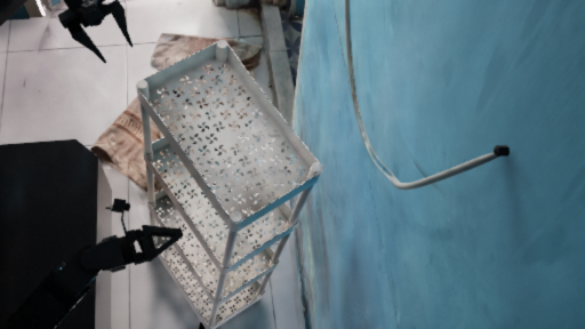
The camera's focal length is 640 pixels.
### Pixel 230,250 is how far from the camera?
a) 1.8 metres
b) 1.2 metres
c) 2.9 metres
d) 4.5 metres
b) 1.2 metres

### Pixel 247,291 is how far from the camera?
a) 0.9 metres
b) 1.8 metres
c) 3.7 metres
b) 1.8 metres

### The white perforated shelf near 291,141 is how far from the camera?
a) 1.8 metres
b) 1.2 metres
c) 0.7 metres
b) 1.2 metres

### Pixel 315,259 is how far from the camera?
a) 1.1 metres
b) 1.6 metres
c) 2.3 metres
b) 1.6 metres

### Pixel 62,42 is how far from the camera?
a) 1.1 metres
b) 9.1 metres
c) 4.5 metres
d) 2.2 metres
d) 2.2 metres

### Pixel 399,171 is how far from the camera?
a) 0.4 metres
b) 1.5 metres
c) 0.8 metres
c) 0.8 metres

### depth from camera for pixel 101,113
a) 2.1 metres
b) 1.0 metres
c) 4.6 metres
a) 2.1 metres

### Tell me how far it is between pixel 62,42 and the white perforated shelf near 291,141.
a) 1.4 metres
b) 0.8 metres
a) 1.4 metres

